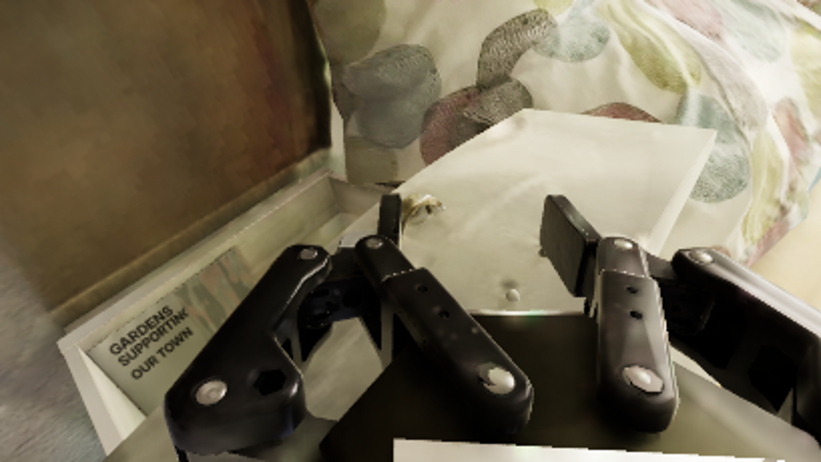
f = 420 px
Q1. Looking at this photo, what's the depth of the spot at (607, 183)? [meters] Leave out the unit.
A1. 0.247

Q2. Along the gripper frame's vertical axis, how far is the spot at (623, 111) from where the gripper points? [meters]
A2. down: 0.038

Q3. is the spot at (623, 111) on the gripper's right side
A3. yes

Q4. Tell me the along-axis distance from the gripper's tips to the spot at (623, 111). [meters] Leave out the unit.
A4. 0.369

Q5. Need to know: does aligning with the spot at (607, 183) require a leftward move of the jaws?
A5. no

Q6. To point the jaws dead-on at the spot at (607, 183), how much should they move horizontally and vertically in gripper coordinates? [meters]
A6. right: 0.094; down: 0.019

